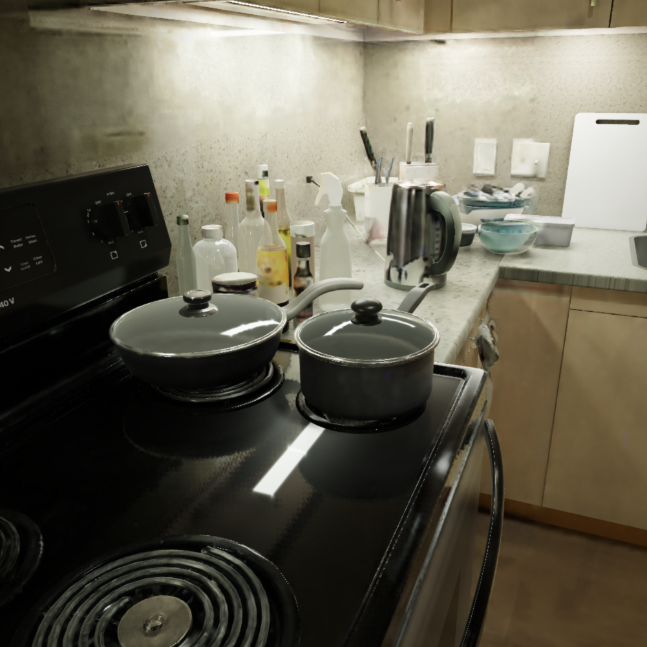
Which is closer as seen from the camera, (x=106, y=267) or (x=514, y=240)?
(x=106, y=267)

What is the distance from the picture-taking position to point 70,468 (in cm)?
75.1

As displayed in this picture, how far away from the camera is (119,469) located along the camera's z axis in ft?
2.45

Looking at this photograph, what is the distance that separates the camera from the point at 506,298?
1.75 m

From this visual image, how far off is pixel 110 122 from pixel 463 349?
2.935ft

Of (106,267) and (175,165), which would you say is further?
(175,165)

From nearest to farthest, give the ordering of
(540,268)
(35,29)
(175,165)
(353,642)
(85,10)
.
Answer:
(353,642), (35,29), (85,10), (175,165), (540,268)

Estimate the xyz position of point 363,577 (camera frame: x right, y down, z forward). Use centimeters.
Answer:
(3.7, 23.2, 58.0)

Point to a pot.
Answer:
(375, 384)

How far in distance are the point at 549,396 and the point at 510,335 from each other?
209 mm

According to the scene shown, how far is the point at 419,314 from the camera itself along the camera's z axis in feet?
4.45

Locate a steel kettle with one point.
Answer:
[411,233]

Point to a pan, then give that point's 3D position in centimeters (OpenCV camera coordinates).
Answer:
(154, 374), at (-23.5, 7.1, 88.1)

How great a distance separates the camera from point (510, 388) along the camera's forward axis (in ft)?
6.01

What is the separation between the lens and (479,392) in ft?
2.94

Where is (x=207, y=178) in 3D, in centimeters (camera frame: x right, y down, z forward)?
(-26.2, -33.0, 143.6)

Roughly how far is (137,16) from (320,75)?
0.86 metres

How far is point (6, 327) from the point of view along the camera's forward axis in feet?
2.68

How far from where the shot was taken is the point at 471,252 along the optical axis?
1.82 metres

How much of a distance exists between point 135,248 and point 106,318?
123 millimetres
